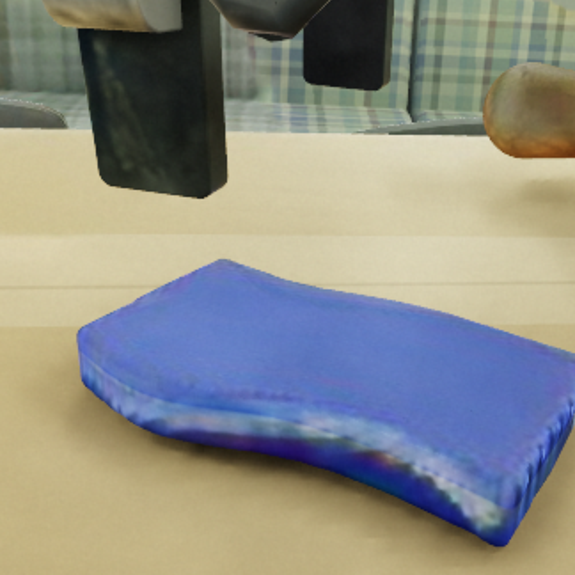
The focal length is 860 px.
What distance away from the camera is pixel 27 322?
253mm

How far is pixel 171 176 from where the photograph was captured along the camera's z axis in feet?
0.470

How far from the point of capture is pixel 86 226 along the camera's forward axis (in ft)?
1.049

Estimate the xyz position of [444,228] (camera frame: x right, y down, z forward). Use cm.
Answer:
(6.1, -2.3, 33.2)

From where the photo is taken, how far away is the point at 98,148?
0.147 metres

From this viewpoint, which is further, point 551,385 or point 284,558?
point 551,385

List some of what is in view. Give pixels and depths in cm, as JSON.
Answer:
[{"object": "blue sponge", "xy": [412, 378], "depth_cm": 19.9}]

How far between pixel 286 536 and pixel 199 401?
36mm

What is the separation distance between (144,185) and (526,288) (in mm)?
175

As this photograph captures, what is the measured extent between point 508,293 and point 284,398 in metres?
0.124

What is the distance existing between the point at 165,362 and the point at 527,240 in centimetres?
17.7

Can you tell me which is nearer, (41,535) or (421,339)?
(41,535)

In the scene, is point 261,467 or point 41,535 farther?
point 261,467

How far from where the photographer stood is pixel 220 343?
208 millimetres

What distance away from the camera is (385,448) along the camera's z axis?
177mm

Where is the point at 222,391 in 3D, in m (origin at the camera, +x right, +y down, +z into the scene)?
(-0.014, 0.023, 0.187)

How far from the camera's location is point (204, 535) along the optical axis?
0.568 ft

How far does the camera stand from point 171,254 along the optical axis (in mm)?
300
